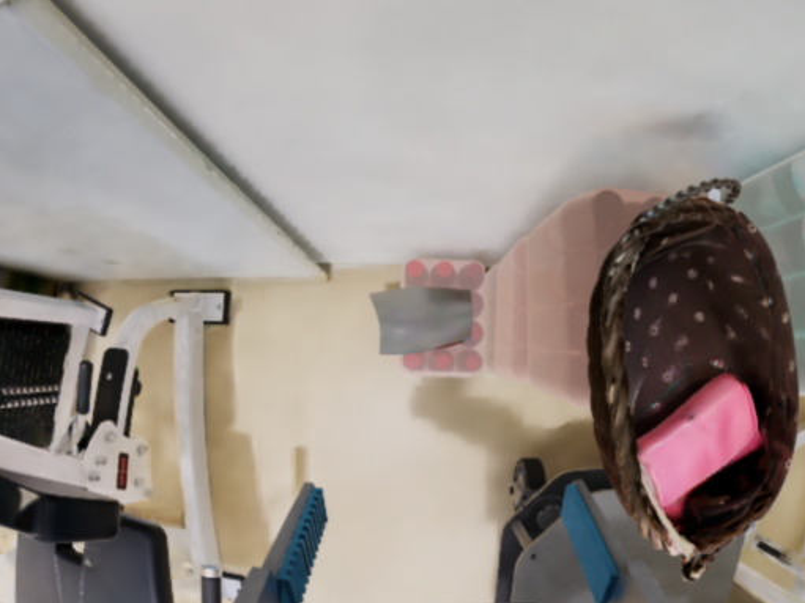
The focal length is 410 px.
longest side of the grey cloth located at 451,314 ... 7.4 inches
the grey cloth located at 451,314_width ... 5.0 inches
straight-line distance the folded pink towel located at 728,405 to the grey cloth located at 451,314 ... 22.2 inches
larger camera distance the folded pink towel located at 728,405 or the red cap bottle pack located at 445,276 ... The red cap bottle pack
